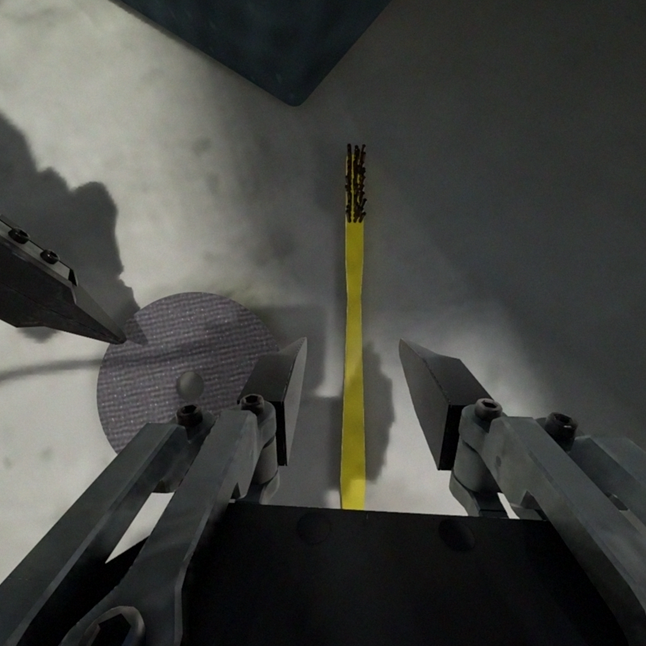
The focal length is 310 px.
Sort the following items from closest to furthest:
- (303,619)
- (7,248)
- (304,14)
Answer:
(303,619) < (7,248) < (304,14)

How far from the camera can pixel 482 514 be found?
6.5 cm

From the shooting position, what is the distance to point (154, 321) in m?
0.174

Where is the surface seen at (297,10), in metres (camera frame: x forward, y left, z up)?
(0.147, 0.012, 0.143)

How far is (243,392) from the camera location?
0.081m

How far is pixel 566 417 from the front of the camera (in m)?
0.064

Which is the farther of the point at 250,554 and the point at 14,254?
the point at 14,254

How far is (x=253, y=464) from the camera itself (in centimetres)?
6.1

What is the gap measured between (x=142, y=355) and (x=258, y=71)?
0.579ft

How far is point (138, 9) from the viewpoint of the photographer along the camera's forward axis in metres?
0.205

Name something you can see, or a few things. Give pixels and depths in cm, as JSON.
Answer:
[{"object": "yellow brush", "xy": [355, 196], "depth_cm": 17.1}]

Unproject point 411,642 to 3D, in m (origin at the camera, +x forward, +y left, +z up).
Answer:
(0.032, -0.009, -0.033)

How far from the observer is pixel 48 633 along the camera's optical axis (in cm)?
3.0

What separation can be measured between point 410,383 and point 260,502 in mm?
67

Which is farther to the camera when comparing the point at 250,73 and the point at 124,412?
the point at 250,73

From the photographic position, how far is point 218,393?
167 mm

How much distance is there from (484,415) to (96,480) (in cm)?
7.1

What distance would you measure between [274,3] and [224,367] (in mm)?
170
